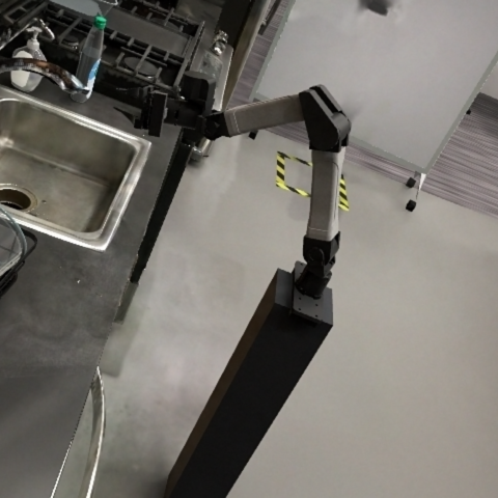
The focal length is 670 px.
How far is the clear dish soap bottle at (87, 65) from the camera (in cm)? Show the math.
Real size ≈ 20.3 cm
Endpoints: (79, 101), (97, 28)
Size in the image = √((97 − 79)² + (101 − 28)²) = 75 px
Distance = focal length × real size / size in the image = 670 × 20.3 / 75 = 181.3 cm
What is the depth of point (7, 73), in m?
1.841
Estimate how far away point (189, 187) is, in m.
3.517
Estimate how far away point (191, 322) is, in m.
2.655
